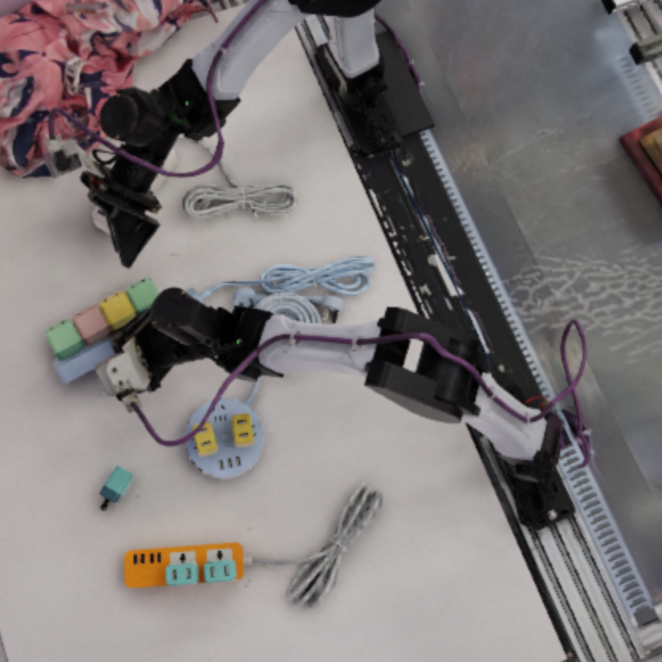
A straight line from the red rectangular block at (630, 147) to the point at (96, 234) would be 84 centimeters long.
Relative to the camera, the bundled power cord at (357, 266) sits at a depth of 140 centimeters.
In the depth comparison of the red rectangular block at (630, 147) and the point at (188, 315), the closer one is the point at (188, 315).
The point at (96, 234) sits 139 centimeters from the camera.
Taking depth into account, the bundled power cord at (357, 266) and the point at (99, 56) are 52 centimeters apart.
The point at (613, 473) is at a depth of 138 centimeters.
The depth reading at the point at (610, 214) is 147 centimeters.
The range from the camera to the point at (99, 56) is 142 centimeters.
